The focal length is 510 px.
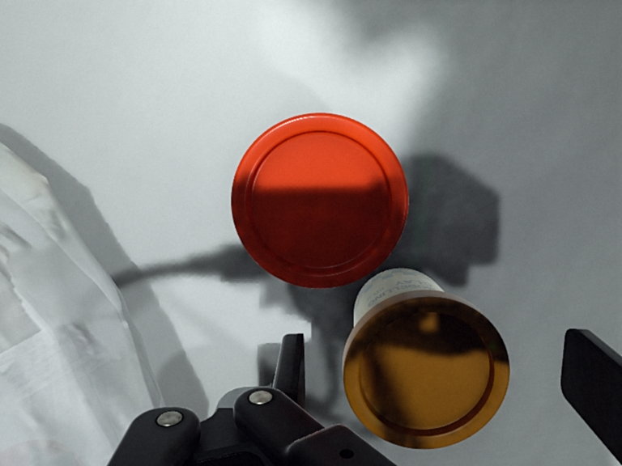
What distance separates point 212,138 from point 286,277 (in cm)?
7.5

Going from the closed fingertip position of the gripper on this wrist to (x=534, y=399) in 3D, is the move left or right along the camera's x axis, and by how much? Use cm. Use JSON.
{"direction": "right", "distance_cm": 5.8}

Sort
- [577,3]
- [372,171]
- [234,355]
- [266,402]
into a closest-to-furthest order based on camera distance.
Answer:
[266,402], [372,171], [577,3], [234,355]

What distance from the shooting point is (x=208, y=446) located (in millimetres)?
105

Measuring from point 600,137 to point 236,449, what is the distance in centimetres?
17.3

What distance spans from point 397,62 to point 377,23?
0.016 metres

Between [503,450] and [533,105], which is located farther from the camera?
[503,450]

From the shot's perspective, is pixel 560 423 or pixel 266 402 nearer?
pixel 266 402

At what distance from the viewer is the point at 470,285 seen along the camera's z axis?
20.8cm

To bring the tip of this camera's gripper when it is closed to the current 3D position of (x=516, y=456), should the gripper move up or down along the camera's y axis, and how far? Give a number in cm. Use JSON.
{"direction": "down", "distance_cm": 6.1}

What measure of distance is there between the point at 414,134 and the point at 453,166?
0.020 metres

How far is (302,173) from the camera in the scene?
0.484 ft

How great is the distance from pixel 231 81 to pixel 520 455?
198mm

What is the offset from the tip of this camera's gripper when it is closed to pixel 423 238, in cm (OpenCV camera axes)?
(0.7, -3.4, 3.8)

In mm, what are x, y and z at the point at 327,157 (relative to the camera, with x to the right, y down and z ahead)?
(5, -22, 146)

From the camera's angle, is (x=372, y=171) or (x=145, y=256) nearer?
(x=372, y=171)

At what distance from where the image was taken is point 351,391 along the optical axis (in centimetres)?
15.7

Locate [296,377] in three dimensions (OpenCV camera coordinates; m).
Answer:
(-0.004, 0.035, 0.126)

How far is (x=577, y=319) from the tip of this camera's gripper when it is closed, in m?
0.084

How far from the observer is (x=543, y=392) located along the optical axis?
0.217 metres

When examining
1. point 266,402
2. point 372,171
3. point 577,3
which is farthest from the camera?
point 577,3

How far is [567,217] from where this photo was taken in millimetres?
201

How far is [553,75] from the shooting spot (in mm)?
190

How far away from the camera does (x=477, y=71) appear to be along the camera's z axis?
7.50 inches

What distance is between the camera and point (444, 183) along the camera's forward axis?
0.199 meters

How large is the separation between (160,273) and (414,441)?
11.6 cm

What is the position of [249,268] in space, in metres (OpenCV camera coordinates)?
(-0.025, 0.014, 0.208)
